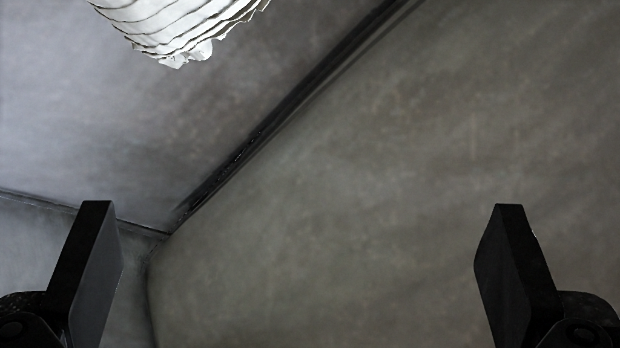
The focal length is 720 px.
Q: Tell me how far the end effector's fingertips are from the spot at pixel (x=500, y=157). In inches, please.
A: roughly 12 in
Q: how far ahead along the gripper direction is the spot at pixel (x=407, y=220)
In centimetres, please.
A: roughly 25 cm
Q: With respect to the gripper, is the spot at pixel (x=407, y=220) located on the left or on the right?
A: right
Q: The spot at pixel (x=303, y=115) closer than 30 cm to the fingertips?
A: no
